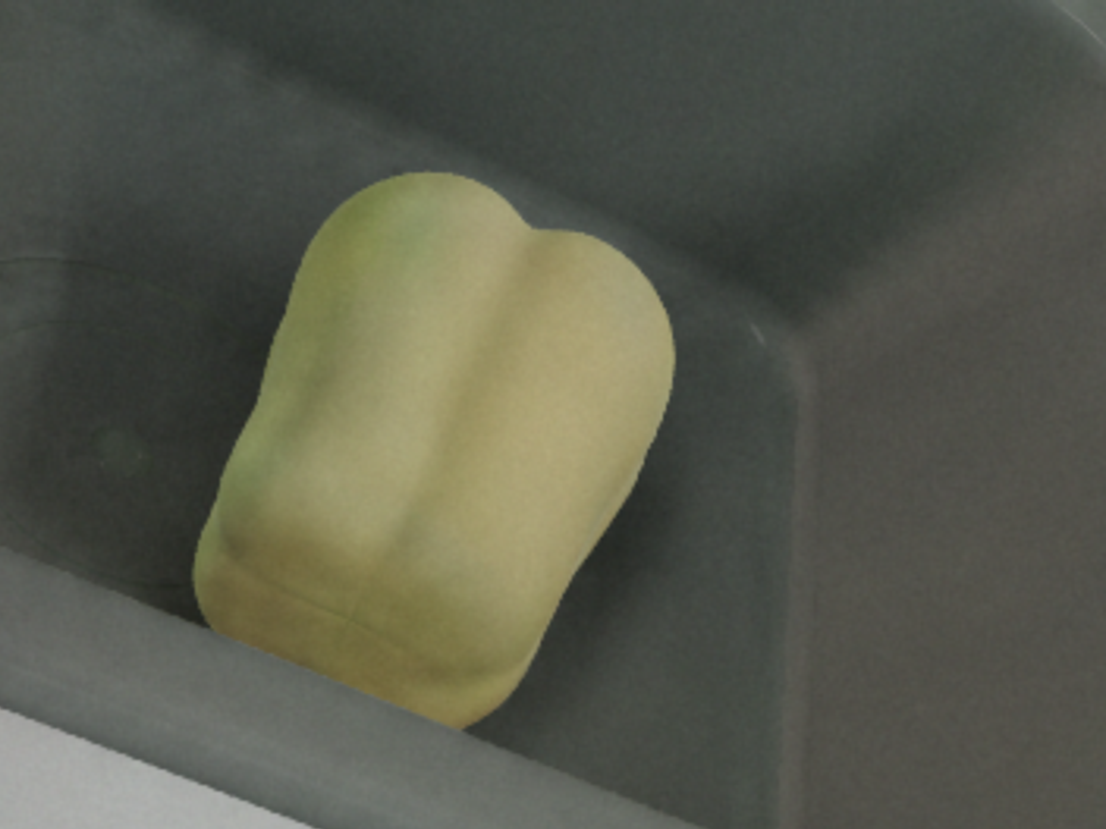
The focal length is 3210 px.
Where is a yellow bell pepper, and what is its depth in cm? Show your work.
Pixel: (410, 365)
Edges: (264, 373), (615, 515)
Apparent size = sqrt((615 - 264)**2 + (515 - 373)**2) = 379 px
True size ~ 4.3 cm
Distance = focal length * true size / apparent size = 3210 * 4.3 / 379 = 36.4 cm
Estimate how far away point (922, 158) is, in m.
0.422
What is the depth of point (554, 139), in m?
0.427
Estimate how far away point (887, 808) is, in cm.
37.2
